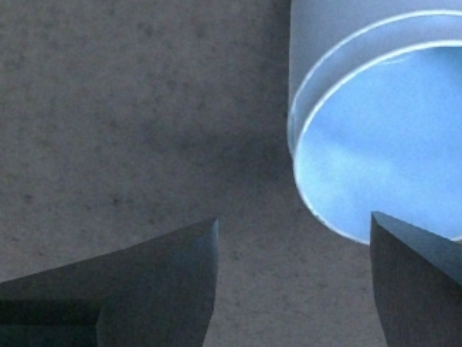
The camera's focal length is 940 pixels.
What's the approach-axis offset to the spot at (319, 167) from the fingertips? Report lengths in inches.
approx. 3.6 in
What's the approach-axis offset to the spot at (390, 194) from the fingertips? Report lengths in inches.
approx. 3.9 in
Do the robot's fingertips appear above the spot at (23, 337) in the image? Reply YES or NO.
YES
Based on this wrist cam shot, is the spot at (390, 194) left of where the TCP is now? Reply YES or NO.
NO
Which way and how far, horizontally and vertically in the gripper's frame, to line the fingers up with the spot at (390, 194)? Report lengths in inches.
1.2 in right / 1.7 in down
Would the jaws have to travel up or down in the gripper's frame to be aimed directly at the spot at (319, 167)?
down
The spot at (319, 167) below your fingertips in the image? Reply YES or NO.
NO
